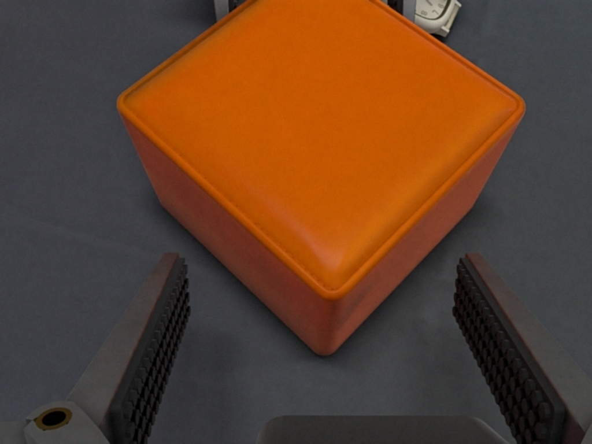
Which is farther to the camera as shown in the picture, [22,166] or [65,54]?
[65,54]

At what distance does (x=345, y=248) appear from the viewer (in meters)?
0.177

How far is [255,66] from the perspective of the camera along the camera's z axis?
0.205m

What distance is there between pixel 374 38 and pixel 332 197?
0.211 feet

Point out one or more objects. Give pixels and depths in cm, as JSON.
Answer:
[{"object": "orange box", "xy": [374, 108], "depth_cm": 19.7}]

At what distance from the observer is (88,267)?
0.842 feet

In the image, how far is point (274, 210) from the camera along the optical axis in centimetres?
18.3

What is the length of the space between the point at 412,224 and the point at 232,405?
0.104 metres

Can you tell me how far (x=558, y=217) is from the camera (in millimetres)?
265

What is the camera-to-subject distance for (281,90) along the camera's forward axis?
201 millimetres

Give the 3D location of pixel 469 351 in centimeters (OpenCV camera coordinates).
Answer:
(6.9, 5.1, 24.0)

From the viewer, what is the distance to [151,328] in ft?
0.475

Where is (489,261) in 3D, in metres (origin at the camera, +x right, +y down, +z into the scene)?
(0.082, 0.017, 0.256)

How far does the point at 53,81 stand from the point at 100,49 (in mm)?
29

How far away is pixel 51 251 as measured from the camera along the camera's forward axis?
260mm

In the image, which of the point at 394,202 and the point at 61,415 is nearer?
the point at 61,415

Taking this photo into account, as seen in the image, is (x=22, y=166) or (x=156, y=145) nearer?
(x=156, y=145)

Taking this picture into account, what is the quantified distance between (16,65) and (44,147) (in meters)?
0.053
